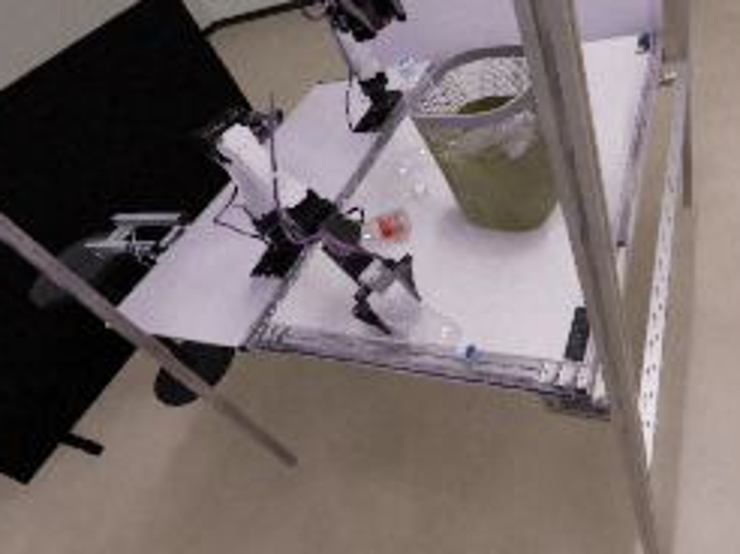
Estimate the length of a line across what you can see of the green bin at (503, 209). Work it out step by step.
Physical size ≈ 38.6 cm
Edge pixels: (458, 51), (501, 231)
Size in pixels = √((501 − 458)² + (231 − 51)²) = 185 px
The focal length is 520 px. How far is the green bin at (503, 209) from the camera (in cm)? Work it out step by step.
Depth = focal length × physical size / size in pixels = 520 × 38.6 / 185 = 108.5 cm
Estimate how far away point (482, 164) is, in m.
0.967
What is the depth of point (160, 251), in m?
1.548
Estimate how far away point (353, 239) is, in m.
0.890
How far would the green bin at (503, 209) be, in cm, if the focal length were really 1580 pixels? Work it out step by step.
Depth = focal length × physical size / size in pixels = 1580 × 38.6 / 185 = 329.7 cm
